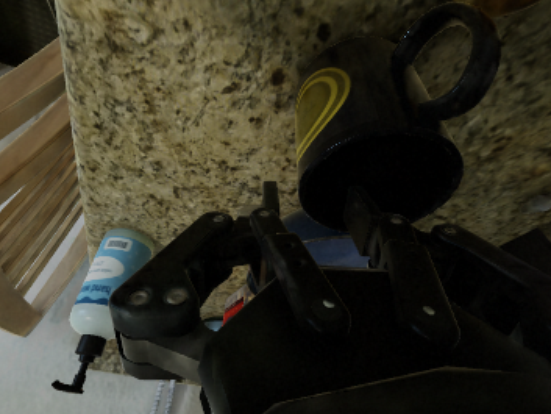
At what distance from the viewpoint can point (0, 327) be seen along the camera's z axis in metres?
0.52

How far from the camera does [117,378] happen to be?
0.67m

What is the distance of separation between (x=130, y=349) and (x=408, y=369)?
68 millimetres

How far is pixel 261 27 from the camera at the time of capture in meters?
0.20

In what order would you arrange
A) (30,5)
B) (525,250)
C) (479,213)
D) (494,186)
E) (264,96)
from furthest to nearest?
(30,5) > (525,250) > (479,213) > (494,186) > (264,96)

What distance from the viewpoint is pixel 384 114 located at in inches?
5.79

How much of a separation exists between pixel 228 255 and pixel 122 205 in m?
0.28

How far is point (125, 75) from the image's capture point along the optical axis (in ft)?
0.72

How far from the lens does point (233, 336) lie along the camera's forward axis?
7.2 cm

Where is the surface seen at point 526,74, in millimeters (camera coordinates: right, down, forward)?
(168, -90, 226)

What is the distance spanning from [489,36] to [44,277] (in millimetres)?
939

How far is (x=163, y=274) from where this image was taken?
0.09m

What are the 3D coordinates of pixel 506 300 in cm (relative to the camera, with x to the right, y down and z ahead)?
(7.9, 3.3, 11.5)

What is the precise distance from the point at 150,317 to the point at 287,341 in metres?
0.03

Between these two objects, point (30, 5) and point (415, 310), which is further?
point (30, 5)

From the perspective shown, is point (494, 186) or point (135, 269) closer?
point (494, 186)

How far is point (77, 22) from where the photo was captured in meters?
0.19

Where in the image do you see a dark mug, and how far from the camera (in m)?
(381,152), 0.237 m
